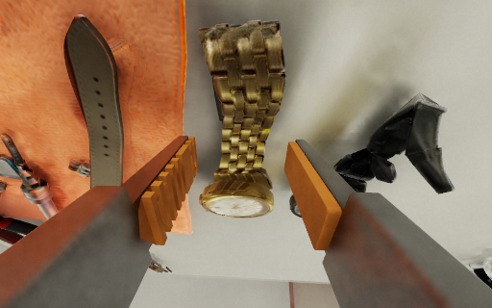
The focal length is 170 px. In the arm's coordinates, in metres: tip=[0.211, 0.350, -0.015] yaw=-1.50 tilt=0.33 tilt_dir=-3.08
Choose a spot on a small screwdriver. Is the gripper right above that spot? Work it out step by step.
Small screwdriver: at (12, 145)
Going straight down, the gripper lands at: (242, 139)
Error right in the image: about -0.125 m
Error up in the image: about -0.014 m
Image right, in the arm's axes = (cos(yaw), sin(yaw)) = (cos(-1.50), sin(-1.50)) = (0.071, -0.997)
Image up, in the arm's axes = (-sin(yaw), cos(yaw)) = (0.997, 0.071)
Move = error right * image right + error up * image up = -0.125 * (0.071, -0.997) + (-0.014) * (0.997, 0.071) = (-0.023, 0.124) m
New position = tip + move = (0.211, 0.350) + (-0.023, 0.124) = (0.188, 0.474) m
Length of the move = sqrt((-0.023)^2 + 0.124^2) = 0.126 m
Lined up (within 0.02 m)? 0.126 >= 0.02, so no
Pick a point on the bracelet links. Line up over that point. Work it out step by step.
Bracelet links: at (86, 171)
Going straight down, the gripper lands at: (242, 139)
Error right in the image: about -0.099 m
Error up in the image: about -0.036 m
Image right, in the arm's axes = (cos(yaw), sin(yaw)) = (cos(-1.50), sin(-1.50)) = (0.071, -0.997)
Image up, in the arm's axes = (-sin(yaw), cos(yaw)) = (0.997, 0.071)
Move = error right * image right + error up * image up = -0.099 * (0.071, -0.997) + (-0.036) * (0.997, 0.071) = (-0.043, 0.096) m
New position = tip + move = (0.211, 0.350) + (-0.043, 0.096) = (0.168, 0.446) m
Length of the move = sqrt((-0.043)^2 + 0.096^2) = 0.105 m
Lined up to begin with (within 0.02 m)? 0.105 >= 0.02, so no
